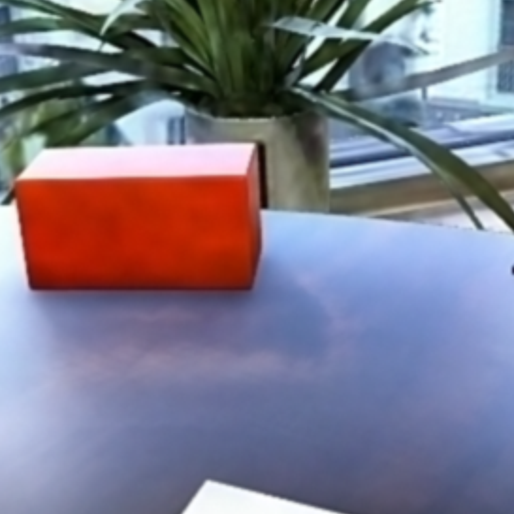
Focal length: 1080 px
In the real world, how wide is the red block near (127, 238) in metres? Number only. Answer: 0.039
how big is the red block near (127, 238) lengthwise
I need it in metres. Number only. Answer: 0.063
